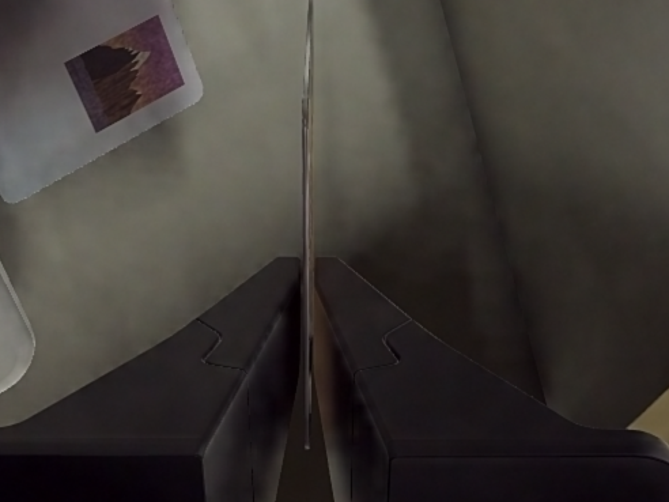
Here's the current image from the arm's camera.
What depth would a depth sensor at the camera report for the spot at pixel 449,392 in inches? 4.1
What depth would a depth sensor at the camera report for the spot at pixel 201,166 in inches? 9.7
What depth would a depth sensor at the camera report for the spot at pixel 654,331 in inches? 11.3
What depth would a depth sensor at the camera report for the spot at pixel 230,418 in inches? 4.0
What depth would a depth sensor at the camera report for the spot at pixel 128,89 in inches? 8.8
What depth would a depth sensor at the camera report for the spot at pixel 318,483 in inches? 12.7
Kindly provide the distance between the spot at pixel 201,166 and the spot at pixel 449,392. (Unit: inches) 6.1
